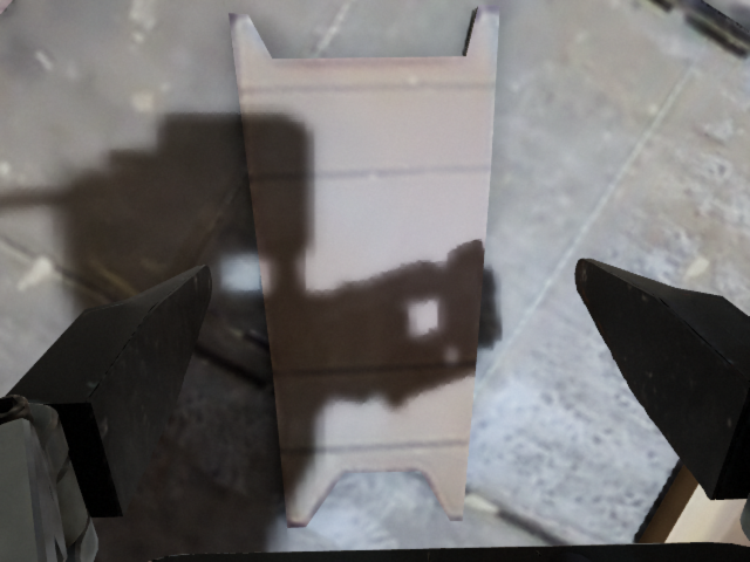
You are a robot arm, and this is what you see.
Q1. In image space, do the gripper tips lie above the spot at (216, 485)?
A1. Yes.

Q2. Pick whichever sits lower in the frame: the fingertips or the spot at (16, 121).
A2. The fingertips are lower in the frame.

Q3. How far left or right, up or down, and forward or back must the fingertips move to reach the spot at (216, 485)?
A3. About 0.059m to the left, 0.092m down and 0.020m forward.

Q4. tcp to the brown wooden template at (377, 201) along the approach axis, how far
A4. 0.049m forward.

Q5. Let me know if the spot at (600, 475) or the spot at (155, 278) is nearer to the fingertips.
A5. The spot at (155, 278) is nearest.

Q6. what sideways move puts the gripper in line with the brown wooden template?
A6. Roughly 0.002m to the left for the brown wooden template.

